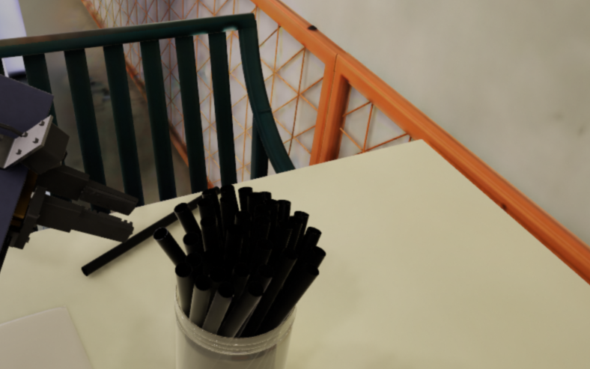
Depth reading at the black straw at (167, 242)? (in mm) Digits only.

440

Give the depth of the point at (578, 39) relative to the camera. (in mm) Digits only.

715

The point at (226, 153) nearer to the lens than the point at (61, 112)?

yes

